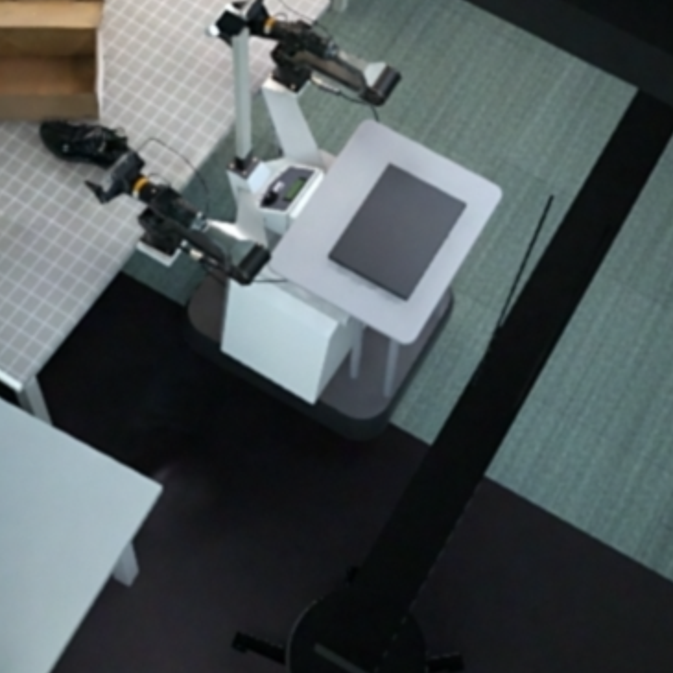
- What's the range from the camera to the black shoe seen at (x=96, y=137)?
- 3.54 metres
- Could you estimate how far the brown cardboard shoe box seen at (x=63, y=54) is from the camera?
- 3.73 metres
- Tell me if pixel (x=484, y=364) is farther away than pixel (x=205, y=583).
- no
